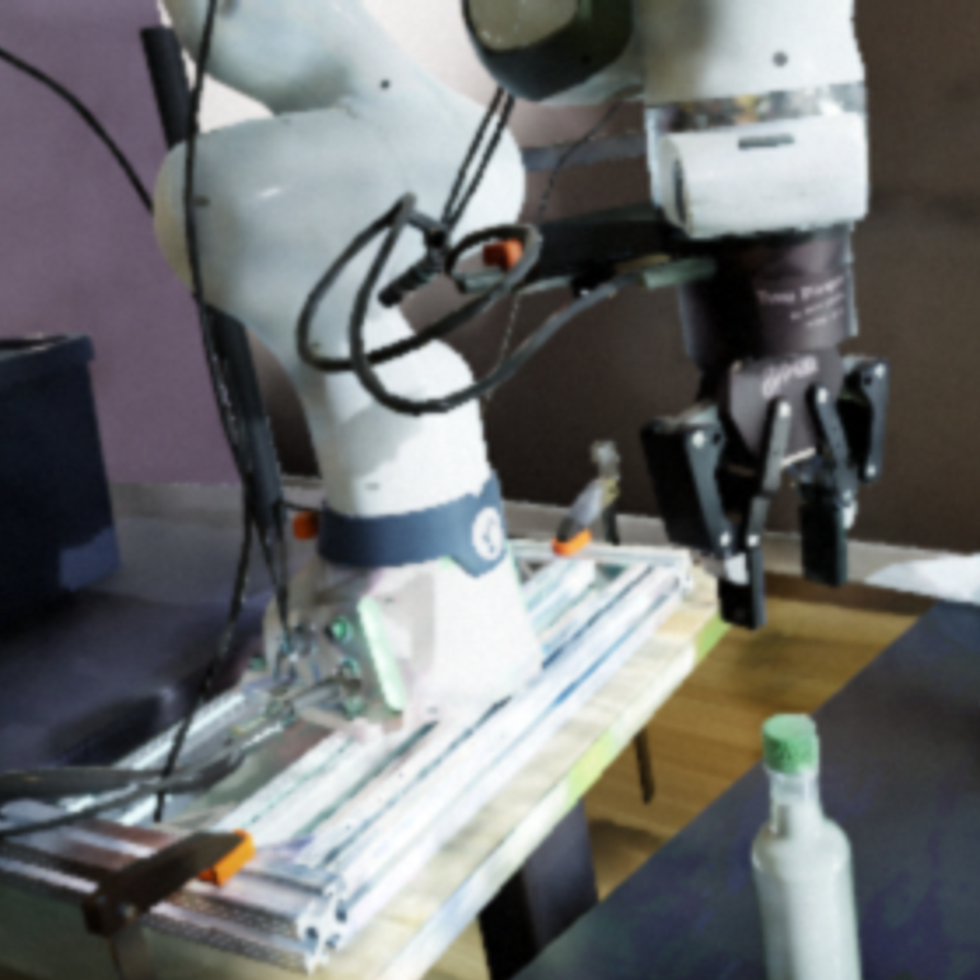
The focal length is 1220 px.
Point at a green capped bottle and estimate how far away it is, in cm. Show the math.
Location: (796, 901)
Endpoints: (756, 892), (853, 884)
Apparent size = sqrt((853 - 756)^2 + (892 - 884)^2) = 97 px
True size ≈ 4.6 cm
Distance = focal length * true size / apparent size = 1220 * 4.6 / 97 = 57.9 cm
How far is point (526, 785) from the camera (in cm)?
77.9
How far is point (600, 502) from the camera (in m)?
1.098
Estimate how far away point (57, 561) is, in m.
1.164
